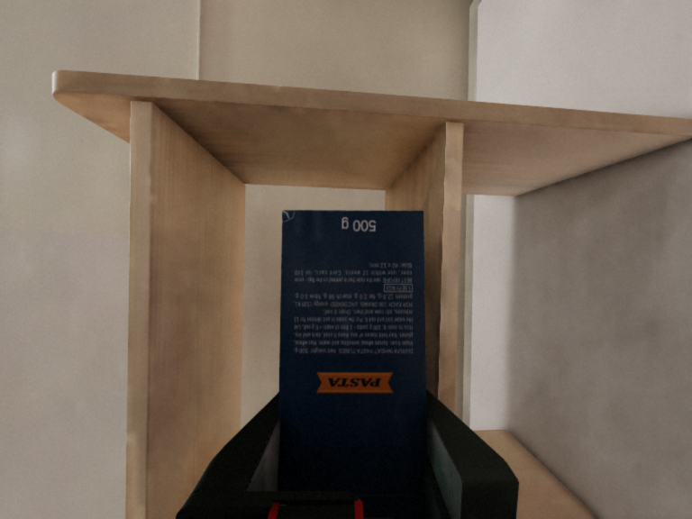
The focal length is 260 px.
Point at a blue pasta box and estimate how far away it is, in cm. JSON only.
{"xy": [358, 396], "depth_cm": 12.6}
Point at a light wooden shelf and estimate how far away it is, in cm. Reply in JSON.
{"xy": [258, 141], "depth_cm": 23.1}
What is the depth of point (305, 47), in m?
0.517
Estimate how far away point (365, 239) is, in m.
0.130
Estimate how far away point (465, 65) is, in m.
0.542
